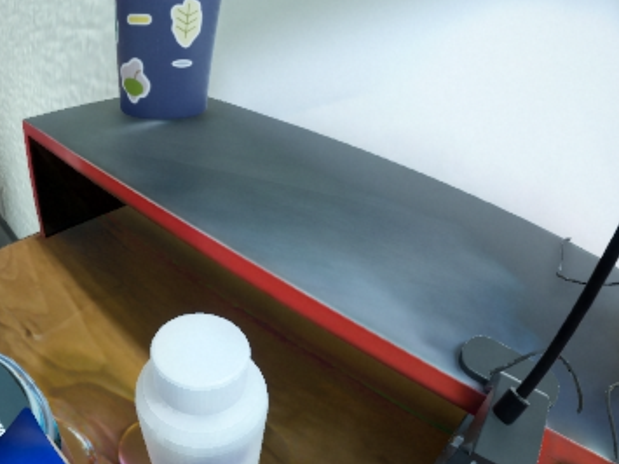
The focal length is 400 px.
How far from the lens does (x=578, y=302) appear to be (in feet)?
0.364

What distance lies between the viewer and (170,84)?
0.395 meters

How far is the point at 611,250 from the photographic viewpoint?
3.98 inches

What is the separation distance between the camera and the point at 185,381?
136 millimetres

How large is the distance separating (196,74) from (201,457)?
0.385 m

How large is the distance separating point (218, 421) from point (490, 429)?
0.104 meters

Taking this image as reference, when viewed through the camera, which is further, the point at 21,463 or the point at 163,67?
the point at 163,67

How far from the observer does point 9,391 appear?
182 millimetres

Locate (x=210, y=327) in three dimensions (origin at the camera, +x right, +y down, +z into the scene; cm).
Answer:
(-4.2, 4.0, 16.2)

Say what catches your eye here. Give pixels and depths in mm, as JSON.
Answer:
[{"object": "black gooseneck lamp", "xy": [483, 463], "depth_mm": 108}]

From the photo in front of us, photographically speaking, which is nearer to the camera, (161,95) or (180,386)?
(180,386)

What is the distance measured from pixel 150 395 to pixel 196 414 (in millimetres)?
23

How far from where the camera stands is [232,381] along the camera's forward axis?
0.465 feet

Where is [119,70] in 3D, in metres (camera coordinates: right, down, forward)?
(-0.212, -0.184, 0.394)

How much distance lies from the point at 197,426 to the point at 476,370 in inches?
4.96

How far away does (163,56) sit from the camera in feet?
1.228

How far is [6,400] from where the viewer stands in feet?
0.579
